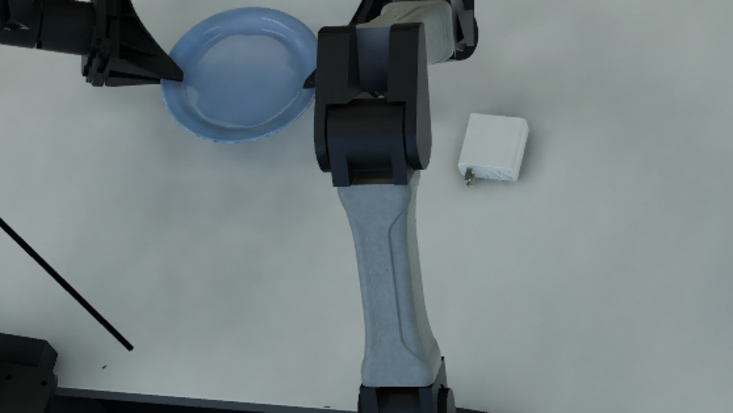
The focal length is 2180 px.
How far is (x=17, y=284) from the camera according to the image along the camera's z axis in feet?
7.548

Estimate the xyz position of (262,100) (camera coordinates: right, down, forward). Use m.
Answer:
(-0.110, -0.111, 2.284)

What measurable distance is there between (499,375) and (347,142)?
386 millimetres

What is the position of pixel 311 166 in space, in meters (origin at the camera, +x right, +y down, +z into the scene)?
(-0.057, -0.042, 2.287)

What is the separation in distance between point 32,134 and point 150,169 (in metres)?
0.152

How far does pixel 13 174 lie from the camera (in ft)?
7.769

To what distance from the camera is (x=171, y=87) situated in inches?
90.50

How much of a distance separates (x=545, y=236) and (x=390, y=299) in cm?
33.5

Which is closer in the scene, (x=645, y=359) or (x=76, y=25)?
(x=645, y=359)

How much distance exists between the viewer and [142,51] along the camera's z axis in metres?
2.292

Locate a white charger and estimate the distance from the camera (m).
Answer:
(503, 154), 2.208 m

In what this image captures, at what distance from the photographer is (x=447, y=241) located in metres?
2.209

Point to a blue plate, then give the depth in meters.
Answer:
[235, 46], 2.327 meters

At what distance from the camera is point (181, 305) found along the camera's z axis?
2243mm

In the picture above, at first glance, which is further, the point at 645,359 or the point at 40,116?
the point at 40,116

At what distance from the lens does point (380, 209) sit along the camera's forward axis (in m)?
1.864

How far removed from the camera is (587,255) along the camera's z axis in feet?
7.104

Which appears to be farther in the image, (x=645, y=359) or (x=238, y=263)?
(x=238, y=263)

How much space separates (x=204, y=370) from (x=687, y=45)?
0.599 m
